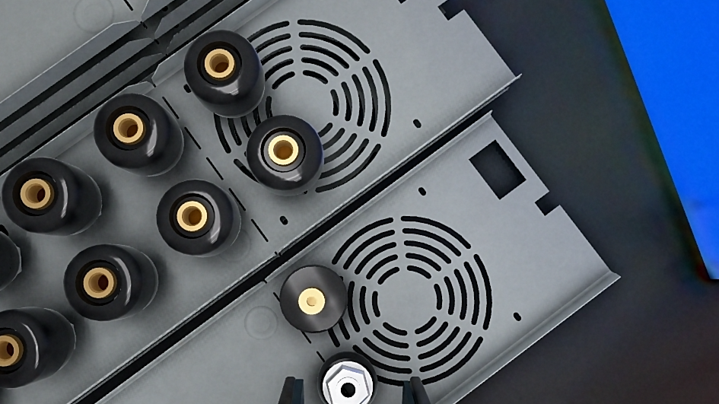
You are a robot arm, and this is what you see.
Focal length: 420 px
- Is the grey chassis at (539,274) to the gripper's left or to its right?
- Right.
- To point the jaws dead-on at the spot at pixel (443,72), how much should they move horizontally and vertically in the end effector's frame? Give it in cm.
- 4.6 cm to the right / 12.9 cm up.
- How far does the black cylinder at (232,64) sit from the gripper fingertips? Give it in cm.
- 14.4 cm.
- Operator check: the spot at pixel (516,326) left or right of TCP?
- Right.
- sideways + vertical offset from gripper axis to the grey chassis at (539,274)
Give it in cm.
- 9.6 cm to the right / 3.3 cm up.
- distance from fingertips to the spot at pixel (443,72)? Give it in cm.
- 15.7 cm.
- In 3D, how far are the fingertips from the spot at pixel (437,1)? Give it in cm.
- 19.0 cm.
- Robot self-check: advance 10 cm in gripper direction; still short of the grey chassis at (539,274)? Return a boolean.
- False
